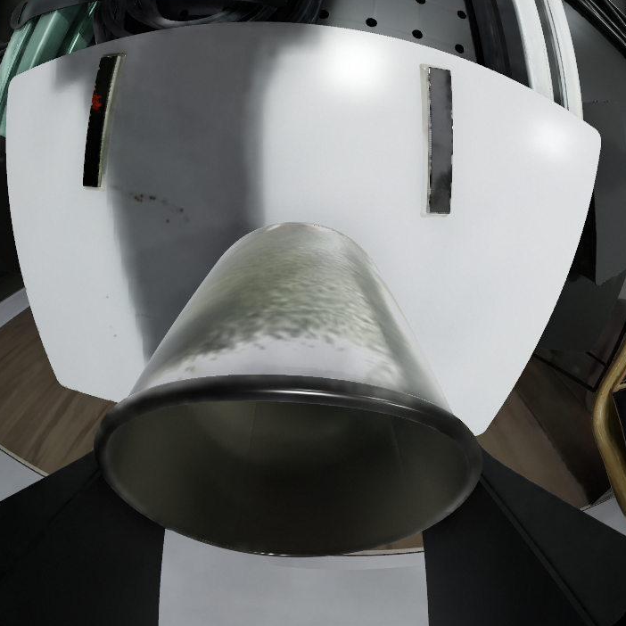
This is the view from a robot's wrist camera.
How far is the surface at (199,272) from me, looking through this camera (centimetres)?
12.2 centimeters
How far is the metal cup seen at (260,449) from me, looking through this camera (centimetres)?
8.6 centimeters
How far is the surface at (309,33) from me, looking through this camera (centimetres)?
7.6 centimeters
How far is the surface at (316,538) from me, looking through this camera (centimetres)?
6.3 centimeters
